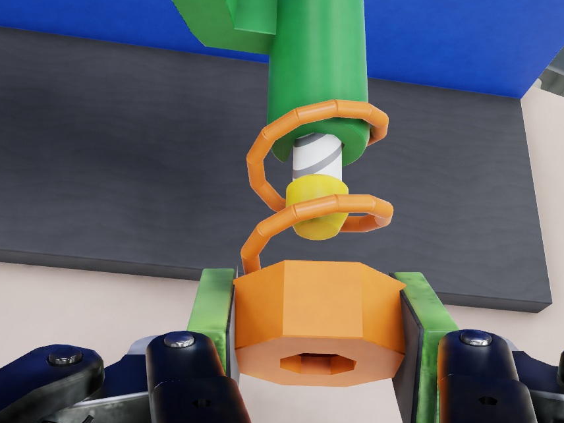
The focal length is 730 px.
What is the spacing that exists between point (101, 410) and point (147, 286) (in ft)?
0.628

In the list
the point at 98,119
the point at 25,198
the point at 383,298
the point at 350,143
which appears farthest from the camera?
the point at 98,119

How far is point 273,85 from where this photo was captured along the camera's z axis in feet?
0.601

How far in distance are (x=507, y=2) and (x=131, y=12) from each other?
6.45 inches

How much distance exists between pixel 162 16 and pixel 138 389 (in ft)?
0.779

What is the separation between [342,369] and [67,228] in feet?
0.553

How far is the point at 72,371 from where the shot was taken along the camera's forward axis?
0.113 meters

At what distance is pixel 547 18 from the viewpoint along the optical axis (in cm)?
31.9

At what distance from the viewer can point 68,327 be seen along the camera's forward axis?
291mm

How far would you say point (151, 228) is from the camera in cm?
30.1

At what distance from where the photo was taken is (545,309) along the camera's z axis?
0.335m

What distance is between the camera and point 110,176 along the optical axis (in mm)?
308

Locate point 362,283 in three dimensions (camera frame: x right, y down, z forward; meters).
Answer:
(0.016, 0.014, 0.145)

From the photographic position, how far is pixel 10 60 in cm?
32.5

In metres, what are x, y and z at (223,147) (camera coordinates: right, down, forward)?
(-0.026, -0.029, 0.325)

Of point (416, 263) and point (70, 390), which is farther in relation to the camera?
point (416, 263)

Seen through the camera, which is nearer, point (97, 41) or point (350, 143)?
point (350, 143)
